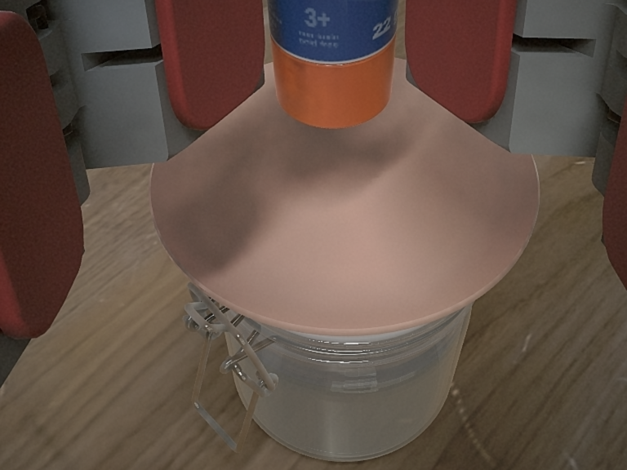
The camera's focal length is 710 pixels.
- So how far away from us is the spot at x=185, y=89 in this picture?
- approximately 4.3 inches
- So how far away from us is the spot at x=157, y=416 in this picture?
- approximately 9.7 inches
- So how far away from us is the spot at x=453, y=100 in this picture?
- approximately 4.7 inches
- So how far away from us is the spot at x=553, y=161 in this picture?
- approximately 12.8 inches
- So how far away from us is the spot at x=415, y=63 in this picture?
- approximately 5.1 inches
